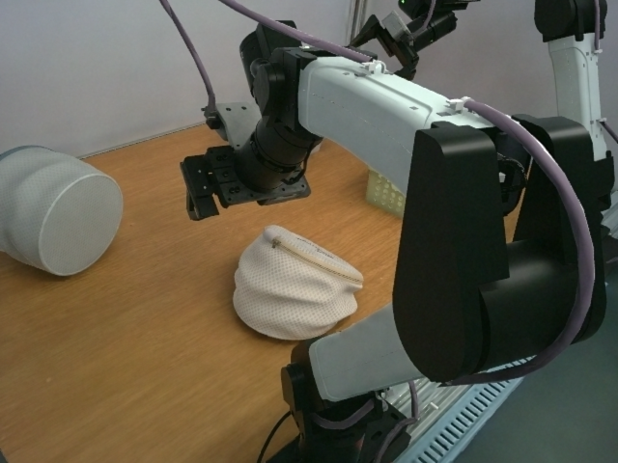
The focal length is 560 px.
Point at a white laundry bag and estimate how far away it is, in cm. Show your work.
Position in the image: (49, 221)
Endpoints: (34, 266), (71, 156)
Apparent span = √((71 - 34)² + (266 - 156)²) = 116 px
Physical span ≈ 15.5 cm
Depth = focal length · physical span / apparent span = 560 · 15.5 / 116 = 74.8 cm
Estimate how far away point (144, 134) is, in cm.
118.9
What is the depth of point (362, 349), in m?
0.411
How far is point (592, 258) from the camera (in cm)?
25.7
